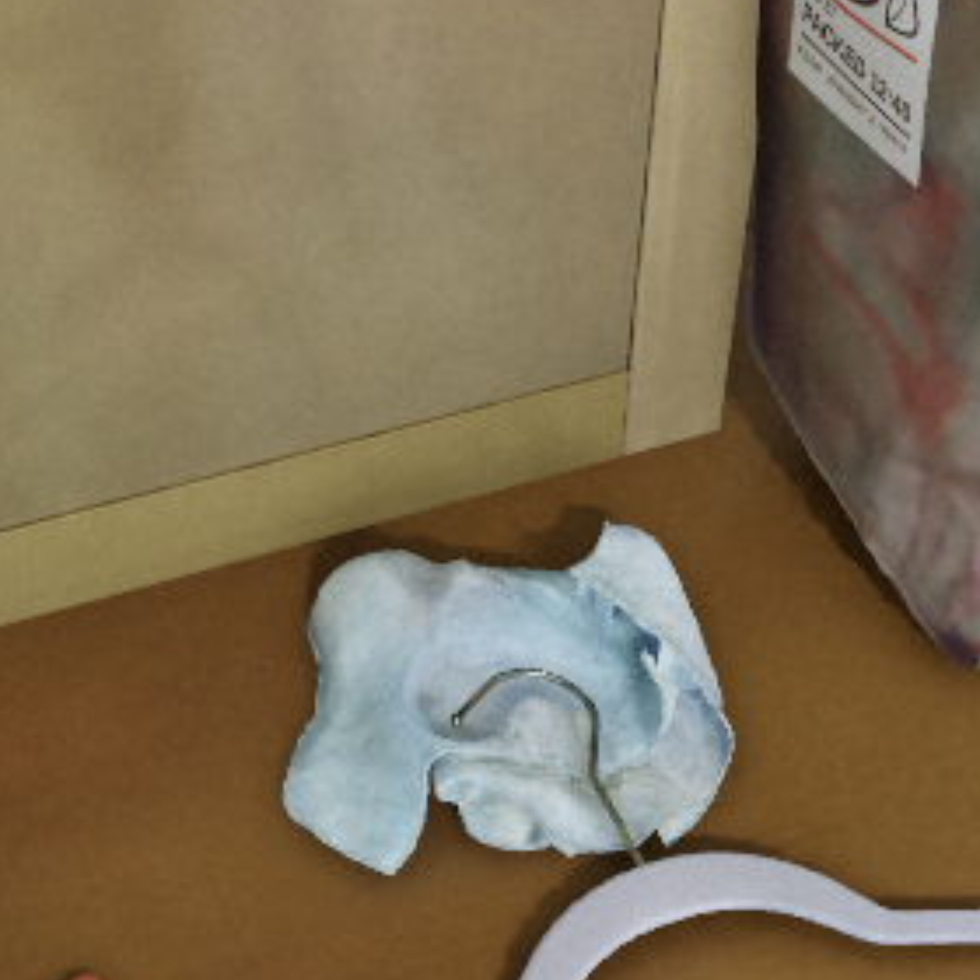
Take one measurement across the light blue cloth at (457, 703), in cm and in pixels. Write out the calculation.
True span: about 13.7 cm
Endpoints: (312, 719), (716, 675)
Apparent span = sqrt((716 - 312)^2 + (719 - 675)^2) = 406 px
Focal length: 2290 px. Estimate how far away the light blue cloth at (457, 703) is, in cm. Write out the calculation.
Distance from the camera = focal length * true span / apparent span = 2290 * 13.7 / 406 = 77.3 cm
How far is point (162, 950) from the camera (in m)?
0.704
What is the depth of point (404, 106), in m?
0.725
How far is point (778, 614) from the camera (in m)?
0.828
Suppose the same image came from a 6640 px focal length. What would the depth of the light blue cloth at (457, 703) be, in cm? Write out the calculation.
Distance from the camera = focal length * true span / apparent span = 6640 * 13.7 / 406 = 224.1 cm
